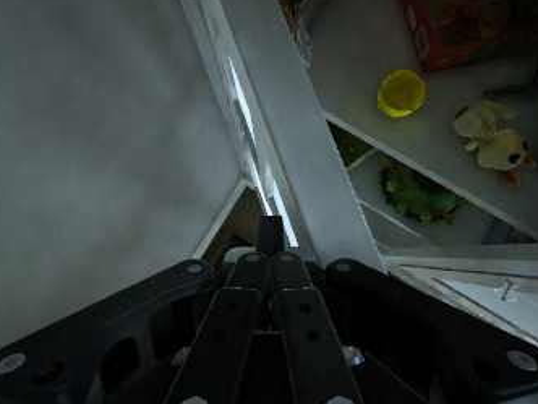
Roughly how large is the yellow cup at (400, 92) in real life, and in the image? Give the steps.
Actual size ≈ 6.3 cm
Edge pixels: (382, 111), (417, 76)
Apparent size = √((417 - 382)² + (111 - 76)²) = 49 px
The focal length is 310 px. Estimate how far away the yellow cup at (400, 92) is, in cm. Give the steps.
Depth = focal length · actual size / apparent size = 310 · 6.3 / 49 = 39.9 cm
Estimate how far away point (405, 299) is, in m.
0.09
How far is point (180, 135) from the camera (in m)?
0.49
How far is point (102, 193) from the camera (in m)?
0.38
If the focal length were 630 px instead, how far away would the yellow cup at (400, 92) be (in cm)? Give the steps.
Depth = focal length · actual size / apparent size = 630 · 6.3 / 49 = 81.0 cm
